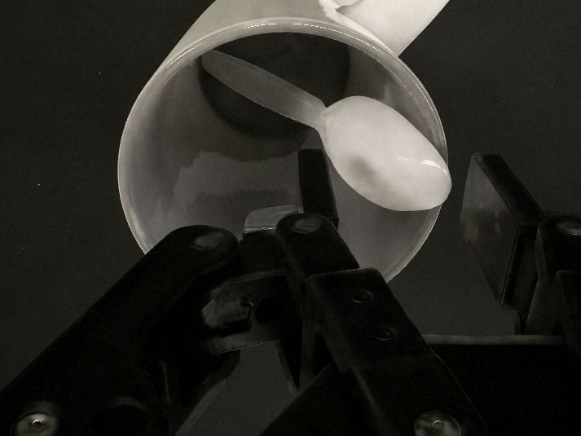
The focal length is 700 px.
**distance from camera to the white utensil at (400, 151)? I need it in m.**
0.179 meters, roughly.

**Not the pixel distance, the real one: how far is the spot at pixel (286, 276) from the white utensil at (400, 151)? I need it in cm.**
Roughly 6.8 centimeters.

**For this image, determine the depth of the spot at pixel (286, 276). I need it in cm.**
Depth: 12.5 centimeters.

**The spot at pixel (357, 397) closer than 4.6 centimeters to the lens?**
no

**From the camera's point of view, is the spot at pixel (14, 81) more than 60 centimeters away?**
no

